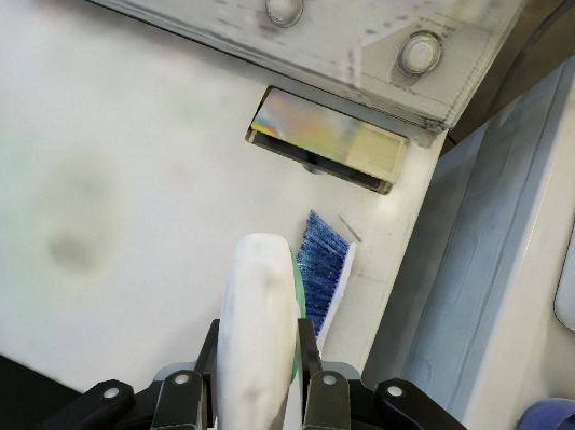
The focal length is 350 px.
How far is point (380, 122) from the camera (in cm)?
52.2
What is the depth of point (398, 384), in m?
0.102
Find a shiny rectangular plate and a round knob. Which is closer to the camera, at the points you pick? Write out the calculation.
Shiny rectangular plate: at (343, 136), depth ≈ 50.1 cm
Round knob: at (425, 57), depth ≈ 41.9 cm
Compare the depths: 41.9 < 50.1
Closer: round knob
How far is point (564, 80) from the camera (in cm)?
46.8
